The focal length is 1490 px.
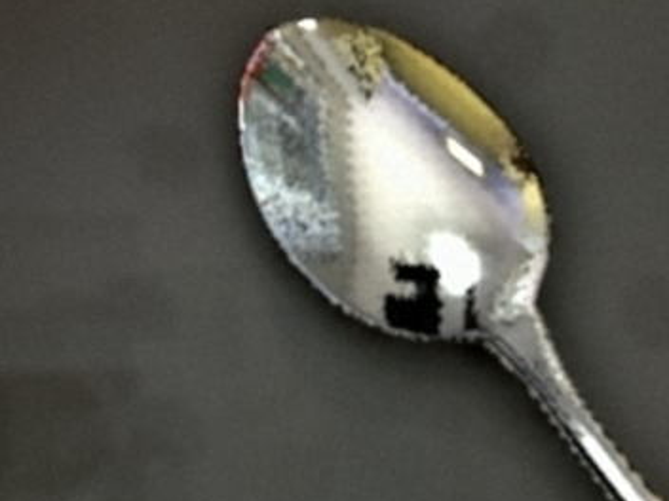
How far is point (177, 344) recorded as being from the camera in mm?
196

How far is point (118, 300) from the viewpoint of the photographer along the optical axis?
196mm

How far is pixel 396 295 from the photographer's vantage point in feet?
0.63

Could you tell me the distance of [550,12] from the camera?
21.2cm

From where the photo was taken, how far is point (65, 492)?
19.0 cm

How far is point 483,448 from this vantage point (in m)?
0.20

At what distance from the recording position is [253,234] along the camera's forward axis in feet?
0.66

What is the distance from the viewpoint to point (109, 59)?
0.20 m
